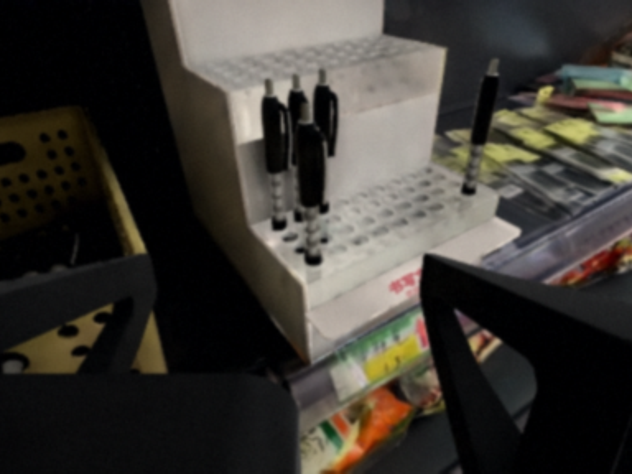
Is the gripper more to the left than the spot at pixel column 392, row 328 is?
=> yes
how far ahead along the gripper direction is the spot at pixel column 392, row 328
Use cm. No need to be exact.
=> 13
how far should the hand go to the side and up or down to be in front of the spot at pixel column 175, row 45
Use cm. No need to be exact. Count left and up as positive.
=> [9, 6]
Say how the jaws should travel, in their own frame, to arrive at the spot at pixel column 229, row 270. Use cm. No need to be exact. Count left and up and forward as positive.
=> [7, -12, 20]
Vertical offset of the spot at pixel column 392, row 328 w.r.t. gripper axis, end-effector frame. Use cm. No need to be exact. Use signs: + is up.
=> -13
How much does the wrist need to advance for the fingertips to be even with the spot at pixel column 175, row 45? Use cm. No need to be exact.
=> 20
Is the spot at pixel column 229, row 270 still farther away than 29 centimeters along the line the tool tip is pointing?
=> no
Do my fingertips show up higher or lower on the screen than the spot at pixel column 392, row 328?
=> higher
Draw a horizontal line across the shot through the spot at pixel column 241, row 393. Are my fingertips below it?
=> no
